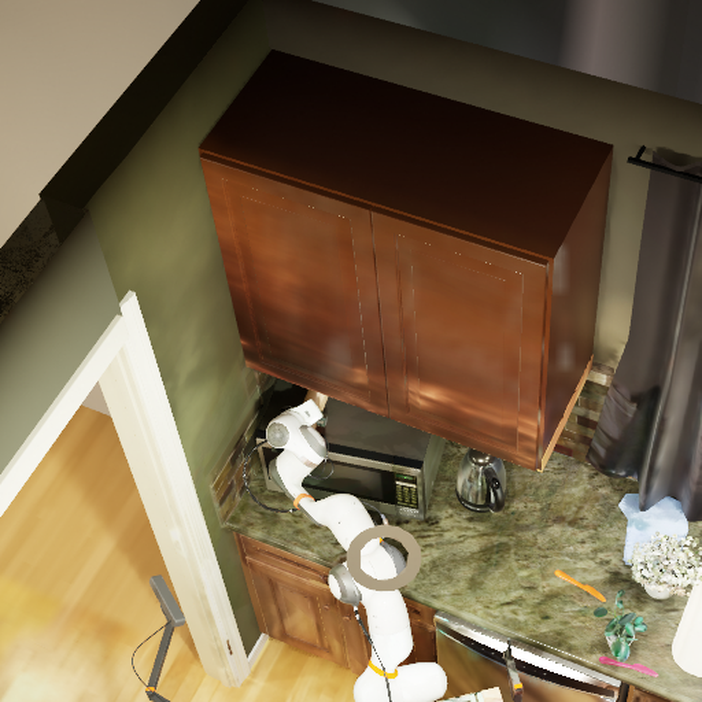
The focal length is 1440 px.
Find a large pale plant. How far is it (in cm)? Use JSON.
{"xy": [656, 573], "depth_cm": 407.8}
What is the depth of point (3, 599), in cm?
544.2
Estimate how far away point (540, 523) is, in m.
4.429
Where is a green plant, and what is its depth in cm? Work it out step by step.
Location: (616, 630)
Opposite edges: (610, 622), (641, 632)
Size in the image = sqrt((641 - 610)^2 + (632 - 622)^2) = 33 px
Real size ≈ 9.0 cm
Depth = focal length * real size / size in the image = 1440 * 9.0 / 33 = 392.7 cm
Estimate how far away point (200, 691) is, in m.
5.159
